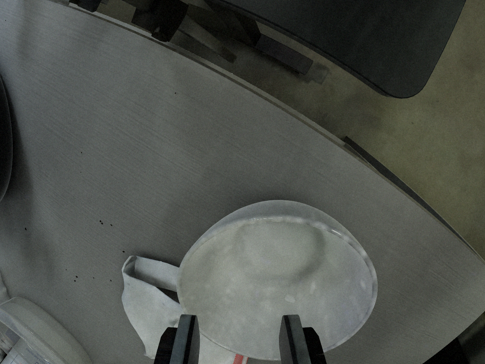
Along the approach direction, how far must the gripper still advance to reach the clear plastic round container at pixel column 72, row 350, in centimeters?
14.2 cm.
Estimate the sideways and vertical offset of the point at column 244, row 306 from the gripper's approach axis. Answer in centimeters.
Right: 0.4 cm and down: 7.4 cm.
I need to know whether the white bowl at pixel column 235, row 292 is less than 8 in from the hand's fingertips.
Yes.
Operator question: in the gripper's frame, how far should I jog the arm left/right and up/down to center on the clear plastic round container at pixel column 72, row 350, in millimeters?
Left: 290 mm and down: 295 mm.
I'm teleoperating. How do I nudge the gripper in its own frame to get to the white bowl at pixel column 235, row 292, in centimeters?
Left: 0.3 cm, down: 6.5 cm and forward: 9.2 cm.
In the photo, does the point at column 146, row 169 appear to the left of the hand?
Yes.
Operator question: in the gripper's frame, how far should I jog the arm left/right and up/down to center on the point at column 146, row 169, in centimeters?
Left: 8.0 cm and up: 3.2 cm.
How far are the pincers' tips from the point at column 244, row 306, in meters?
0.112 m.
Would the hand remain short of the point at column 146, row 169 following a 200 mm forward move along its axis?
No.
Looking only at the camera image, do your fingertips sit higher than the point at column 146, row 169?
No.
